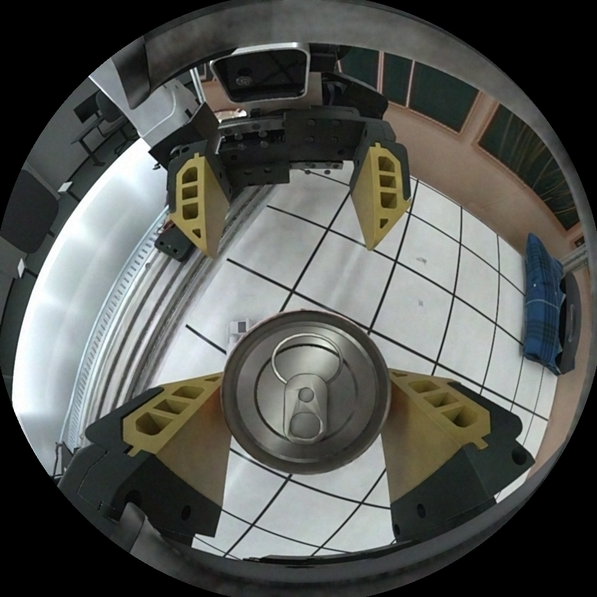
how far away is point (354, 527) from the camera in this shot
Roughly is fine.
about 6 in
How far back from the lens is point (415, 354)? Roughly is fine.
about 9 in
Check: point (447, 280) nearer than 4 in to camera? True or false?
false
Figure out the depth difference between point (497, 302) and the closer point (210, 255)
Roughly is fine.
about 5 in
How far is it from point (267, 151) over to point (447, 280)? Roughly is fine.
about 11 in
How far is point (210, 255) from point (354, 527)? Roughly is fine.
about 14 in
